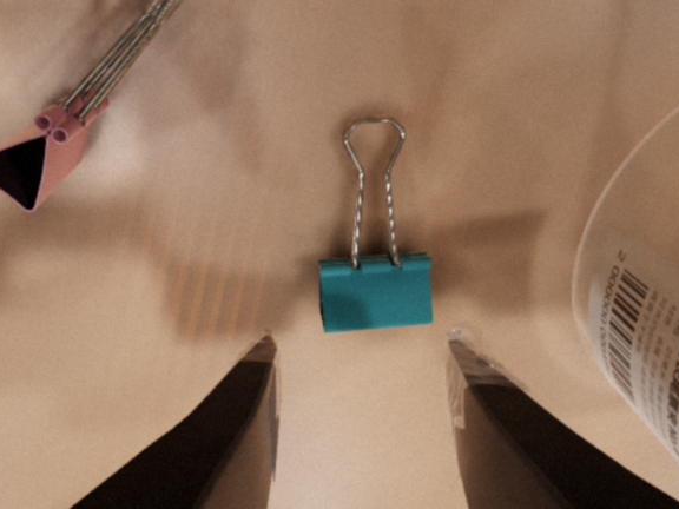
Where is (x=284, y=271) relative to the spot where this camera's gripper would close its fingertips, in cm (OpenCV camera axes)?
(-1.8, -1.8, 2.3)

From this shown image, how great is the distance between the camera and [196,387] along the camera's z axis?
14.4cm

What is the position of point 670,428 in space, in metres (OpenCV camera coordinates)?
(0.065, 0.034, 0.111)

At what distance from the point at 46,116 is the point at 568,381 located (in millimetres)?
145

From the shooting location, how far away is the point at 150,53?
0.106 m

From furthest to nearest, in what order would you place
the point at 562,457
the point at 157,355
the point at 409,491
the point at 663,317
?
the point at 409,491 > the point at 157,355 > the point at 663,317 > the point at 562,457

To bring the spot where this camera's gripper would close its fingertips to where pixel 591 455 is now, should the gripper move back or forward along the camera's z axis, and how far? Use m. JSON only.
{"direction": "back", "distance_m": 0.036}

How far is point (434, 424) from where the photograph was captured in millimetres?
161

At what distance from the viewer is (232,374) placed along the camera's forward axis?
0.300ft

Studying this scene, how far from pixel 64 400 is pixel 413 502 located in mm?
107

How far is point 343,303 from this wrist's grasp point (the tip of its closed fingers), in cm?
2.2

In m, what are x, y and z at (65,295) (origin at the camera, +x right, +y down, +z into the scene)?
(-0.063, 0.009, 0.127)

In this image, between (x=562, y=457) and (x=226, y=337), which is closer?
(x=562, y=457)

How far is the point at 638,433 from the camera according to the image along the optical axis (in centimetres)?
17.4

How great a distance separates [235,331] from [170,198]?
0.123 ft

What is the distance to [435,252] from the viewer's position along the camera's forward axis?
0.134 metres

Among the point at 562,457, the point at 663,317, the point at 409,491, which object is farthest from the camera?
the point at 409,491

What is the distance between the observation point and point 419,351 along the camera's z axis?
5.82 inches

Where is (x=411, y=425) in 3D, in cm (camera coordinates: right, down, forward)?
(2.1, 4.9, 16.0)

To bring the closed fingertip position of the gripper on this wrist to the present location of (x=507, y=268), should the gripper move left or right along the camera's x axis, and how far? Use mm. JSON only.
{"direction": "right", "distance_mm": 37}

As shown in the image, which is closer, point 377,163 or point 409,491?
point 377,163

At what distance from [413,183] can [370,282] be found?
0.024 metres

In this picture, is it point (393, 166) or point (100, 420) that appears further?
point (100, 420)

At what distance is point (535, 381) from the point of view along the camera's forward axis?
0.158m

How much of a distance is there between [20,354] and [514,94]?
0.128 meters

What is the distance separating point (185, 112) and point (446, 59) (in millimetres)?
54

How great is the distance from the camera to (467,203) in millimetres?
129
